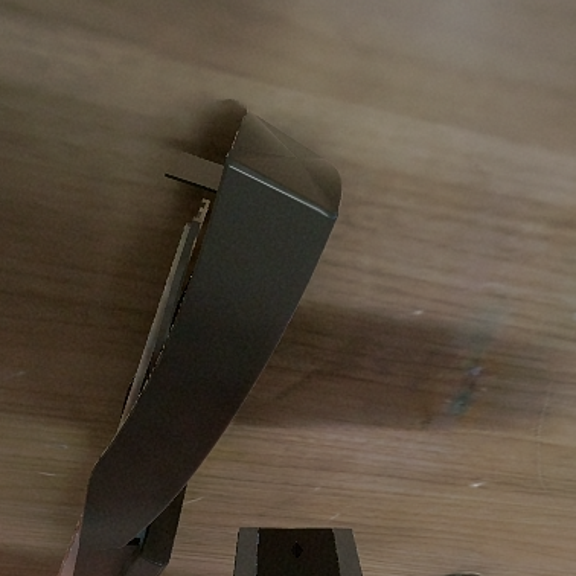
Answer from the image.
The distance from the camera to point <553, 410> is 0.139 meters.
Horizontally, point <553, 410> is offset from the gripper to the right.
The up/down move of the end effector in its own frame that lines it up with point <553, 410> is 0.014 meters up.
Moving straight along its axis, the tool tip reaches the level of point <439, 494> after 0.060 meters.
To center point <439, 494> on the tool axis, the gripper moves 0.068 meters right and 0.042 meters down.
